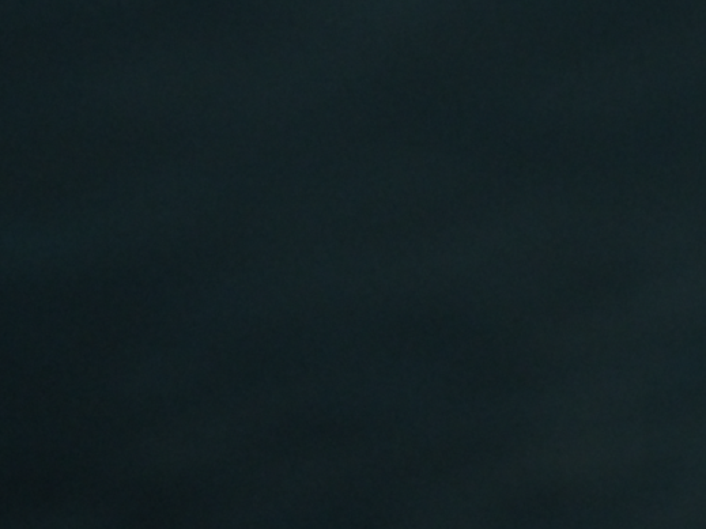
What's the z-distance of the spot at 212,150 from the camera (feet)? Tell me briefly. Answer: It's about 6.3 ft away.
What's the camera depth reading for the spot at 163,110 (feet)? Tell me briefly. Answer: That's 6.1 ft.
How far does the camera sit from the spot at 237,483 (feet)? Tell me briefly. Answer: Estimated at 7.7 ft.
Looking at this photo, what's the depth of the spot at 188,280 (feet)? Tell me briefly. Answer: About 6.7 ft from the camera.
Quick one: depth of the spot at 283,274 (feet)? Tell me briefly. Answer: 6.8 ft.
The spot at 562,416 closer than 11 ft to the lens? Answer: yes
